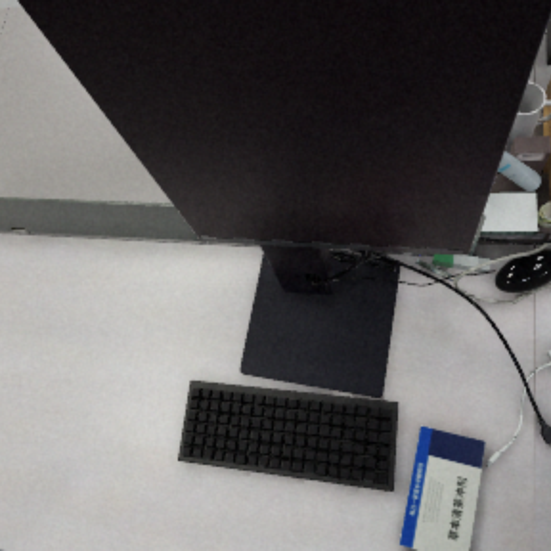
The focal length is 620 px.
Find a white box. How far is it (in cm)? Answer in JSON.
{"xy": [446, 525], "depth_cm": 92.5}
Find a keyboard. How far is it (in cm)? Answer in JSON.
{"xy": [303, 439], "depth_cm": 100.8}
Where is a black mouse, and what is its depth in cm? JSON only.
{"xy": [542, 263], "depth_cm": 99.4}
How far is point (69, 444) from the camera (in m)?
1.129
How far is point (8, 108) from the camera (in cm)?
142.7
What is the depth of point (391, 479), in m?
0.966
